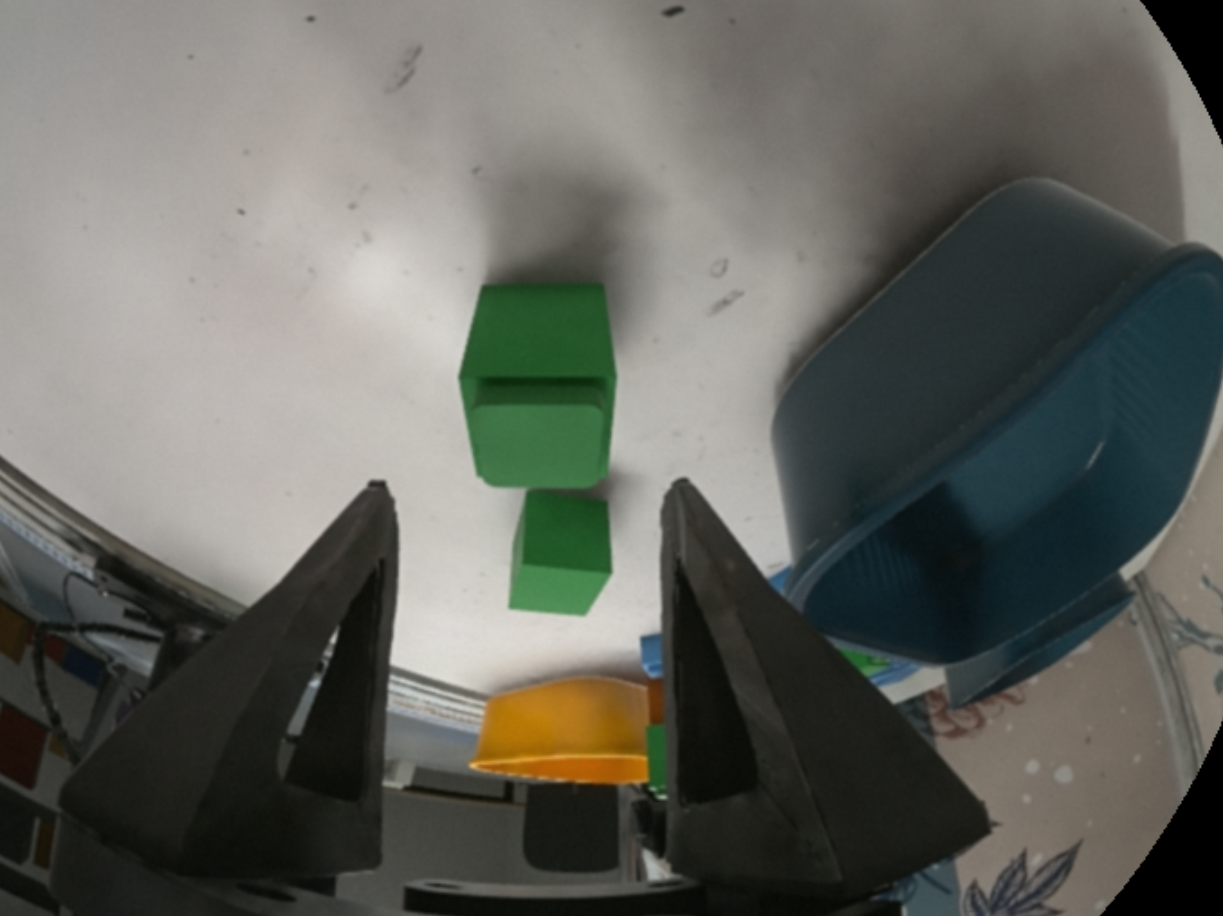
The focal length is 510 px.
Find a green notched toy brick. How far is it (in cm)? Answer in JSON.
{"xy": [533, 424], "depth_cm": 10.1}
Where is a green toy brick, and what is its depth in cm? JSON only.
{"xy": [581, 558], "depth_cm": 17.1}
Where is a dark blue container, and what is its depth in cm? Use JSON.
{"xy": [958, 439], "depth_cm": 7.3}
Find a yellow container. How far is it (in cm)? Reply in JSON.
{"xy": [576, 711], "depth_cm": 31.8}
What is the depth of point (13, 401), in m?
0.156
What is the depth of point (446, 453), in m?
0.174
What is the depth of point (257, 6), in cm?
7.0
